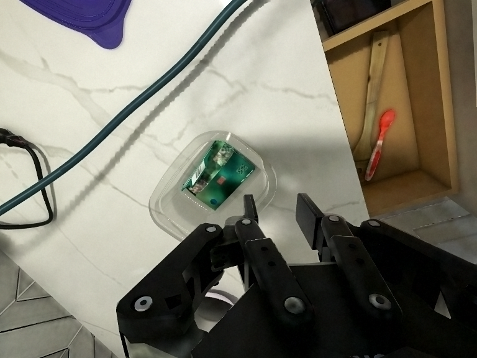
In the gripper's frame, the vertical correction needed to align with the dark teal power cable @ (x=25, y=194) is 0.025 m down.
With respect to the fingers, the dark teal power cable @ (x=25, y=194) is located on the left.
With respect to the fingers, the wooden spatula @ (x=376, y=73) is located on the right.
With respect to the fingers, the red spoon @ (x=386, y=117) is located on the right.
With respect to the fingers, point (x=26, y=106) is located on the left.
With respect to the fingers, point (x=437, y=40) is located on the right.
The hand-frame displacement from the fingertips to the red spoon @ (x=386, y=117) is 0.268 m right, 0.034 m up and 0.302 m forward.
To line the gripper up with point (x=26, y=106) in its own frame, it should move 0.304 m left and 0.060 m up.
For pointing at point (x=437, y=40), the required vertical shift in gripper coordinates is up.
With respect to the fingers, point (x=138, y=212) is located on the left.
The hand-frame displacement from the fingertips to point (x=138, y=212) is 0.179 m left, 0.102 m down and 0.192 m forward.
